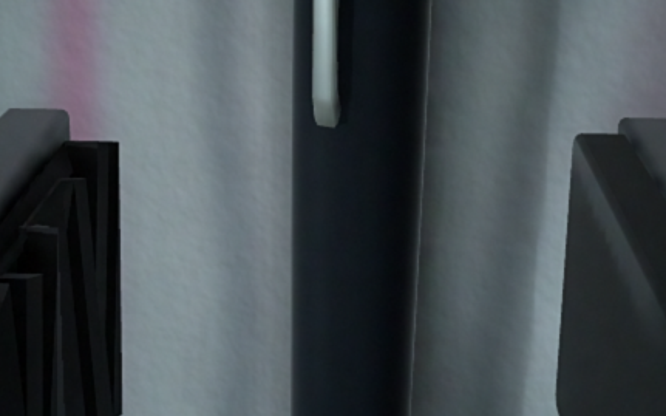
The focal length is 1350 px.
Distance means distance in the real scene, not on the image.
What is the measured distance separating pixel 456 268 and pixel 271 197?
20mm

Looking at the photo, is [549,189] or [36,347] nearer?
[36,347]

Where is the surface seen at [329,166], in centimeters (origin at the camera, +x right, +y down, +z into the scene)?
(0.0, -0.4, 12.0)

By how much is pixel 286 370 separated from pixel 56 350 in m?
0.075

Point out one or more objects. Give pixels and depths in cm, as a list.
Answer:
- black pen (373, 297): 12.4 cm

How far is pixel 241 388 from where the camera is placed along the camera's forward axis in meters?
0.141

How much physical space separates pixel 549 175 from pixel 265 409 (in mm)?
38

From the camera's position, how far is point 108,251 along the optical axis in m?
0.083

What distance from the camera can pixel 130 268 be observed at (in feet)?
0.447

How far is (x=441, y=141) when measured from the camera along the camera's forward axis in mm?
131

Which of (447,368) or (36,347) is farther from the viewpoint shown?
(447,368)

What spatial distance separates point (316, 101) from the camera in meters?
0.116

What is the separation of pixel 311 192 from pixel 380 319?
1.4cm

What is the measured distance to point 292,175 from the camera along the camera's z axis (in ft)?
0.407

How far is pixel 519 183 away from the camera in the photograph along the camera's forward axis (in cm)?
13.3

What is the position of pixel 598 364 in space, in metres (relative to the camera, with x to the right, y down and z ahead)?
(0.014, 0.008, 0.074)

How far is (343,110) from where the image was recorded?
11.7 cm
